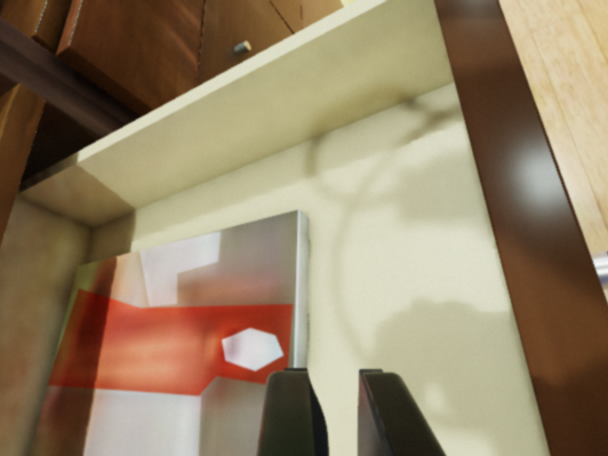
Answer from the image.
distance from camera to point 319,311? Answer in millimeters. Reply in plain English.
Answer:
From the lens, point 319,311 is about 239 millimetres away.
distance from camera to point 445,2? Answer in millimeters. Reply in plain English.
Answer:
From the lens, point 445,2 is about 134 millimetres away.
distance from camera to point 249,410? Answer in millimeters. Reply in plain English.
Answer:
From the lens, point 249,410 is about 222 millimetres away.
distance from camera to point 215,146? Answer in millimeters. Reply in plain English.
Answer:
From the lens, point 215,146 is about 295 millimetres away.
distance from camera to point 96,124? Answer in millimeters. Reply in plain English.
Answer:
From the lens, point 96,124 is about 323 millimetres away.
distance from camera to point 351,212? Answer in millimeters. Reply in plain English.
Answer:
From the lens, point 351,212 is about 253 millimetres away.
